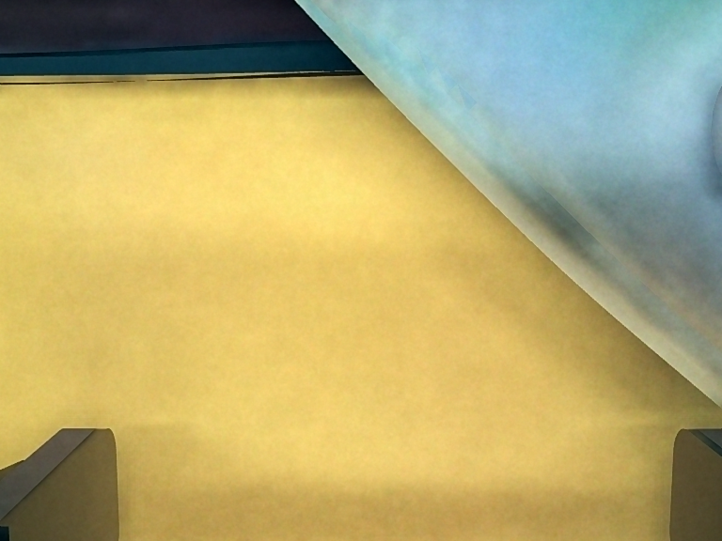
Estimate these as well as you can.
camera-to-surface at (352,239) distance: 13.5 cm
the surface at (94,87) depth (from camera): 13.2 cm
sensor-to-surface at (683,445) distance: 12.0 cm
